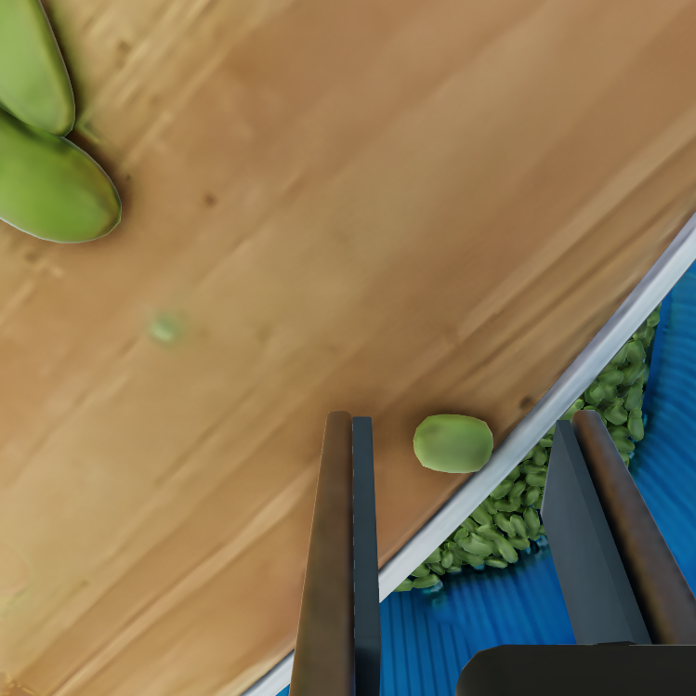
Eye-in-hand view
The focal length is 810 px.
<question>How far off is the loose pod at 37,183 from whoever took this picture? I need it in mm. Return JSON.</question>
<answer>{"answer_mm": 115}</answer>
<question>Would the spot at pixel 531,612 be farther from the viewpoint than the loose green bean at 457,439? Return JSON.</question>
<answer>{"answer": true}</answer>
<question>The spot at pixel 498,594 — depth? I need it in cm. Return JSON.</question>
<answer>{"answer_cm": 49.1}</answer>
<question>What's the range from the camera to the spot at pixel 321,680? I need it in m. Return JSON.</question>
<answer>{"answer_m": 0.087}</answer>
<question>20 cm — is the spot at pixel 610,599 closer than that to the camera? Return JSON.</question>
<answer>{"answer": true}</answer>
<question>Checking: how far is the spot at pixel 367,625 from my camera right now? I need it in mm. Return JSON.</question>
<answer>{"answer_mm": 94}</answer>
